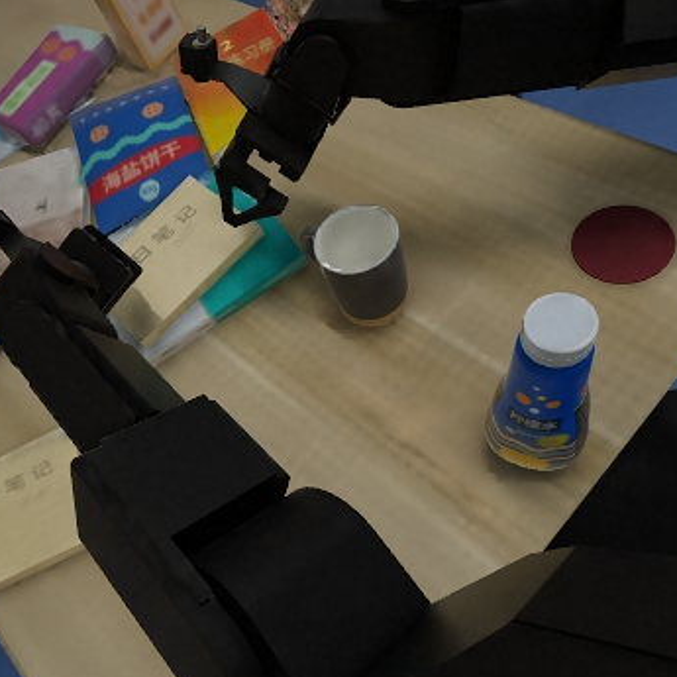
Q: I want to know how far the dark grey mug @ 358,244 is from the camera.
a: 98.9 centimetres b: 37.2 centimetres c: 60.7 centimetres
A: c
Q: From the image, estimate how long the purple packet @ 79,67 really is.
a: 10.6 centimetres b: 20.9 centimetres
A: b
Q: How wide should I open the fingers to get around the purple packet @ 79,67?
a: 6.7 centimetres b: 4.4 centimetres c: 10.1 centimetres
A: c
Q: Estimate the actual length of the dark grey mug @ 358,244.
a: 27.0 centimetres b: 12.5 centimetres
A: b
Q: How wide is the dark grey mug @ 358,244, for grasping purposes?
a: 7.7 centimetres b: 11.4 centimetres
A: a
